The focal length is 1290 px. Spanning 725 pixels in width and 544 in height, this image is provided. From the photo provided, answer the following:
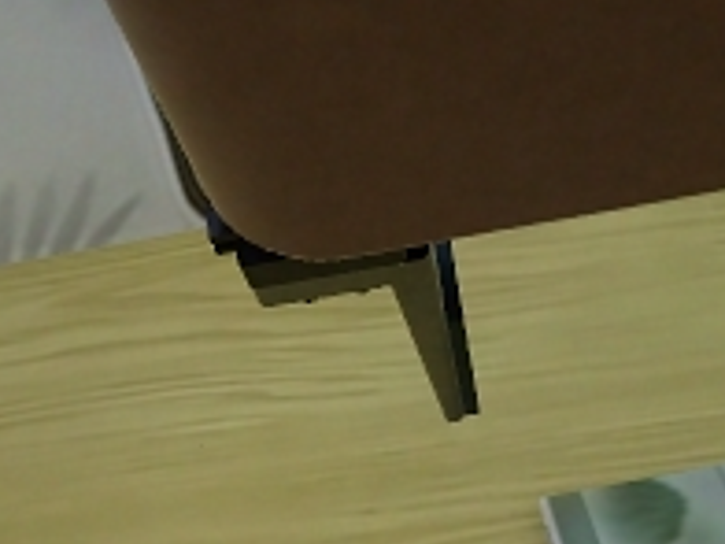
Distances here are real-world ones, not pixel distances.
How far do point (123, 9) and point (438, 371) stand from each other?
0.115m

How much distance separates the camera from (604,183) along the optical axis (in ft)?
0.553

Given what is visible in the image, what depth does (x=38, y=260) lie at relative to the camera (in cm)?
52.3

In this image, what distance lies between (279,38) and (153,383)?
12.01 inches

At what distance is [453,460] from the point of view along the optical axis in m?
0.363

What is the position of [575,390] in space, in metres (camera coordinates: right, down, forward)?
(0.063, 0.035, 0.380)

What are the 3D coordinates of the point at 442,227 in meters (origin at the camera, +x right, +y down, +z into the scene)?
(0.011, -0.006, 0.173)

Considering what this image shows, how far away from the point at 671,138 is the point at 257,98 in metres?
0.052

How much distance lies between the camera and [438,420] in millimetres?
381

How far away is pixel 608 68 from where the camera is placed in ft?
0.484

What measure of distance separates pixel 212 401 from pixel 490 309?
96 mm

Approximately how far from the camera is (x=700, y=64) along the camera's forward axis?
149 millimetres

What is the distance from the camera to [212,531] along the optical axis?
35.7cm

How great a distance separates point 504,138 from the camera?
15.7 cm

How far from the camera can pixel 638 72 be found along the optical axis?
0.149 meters

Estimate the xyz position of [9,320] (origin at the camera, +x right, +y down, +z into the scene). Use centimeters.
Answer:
(-13.3, 1.9, 48.6)
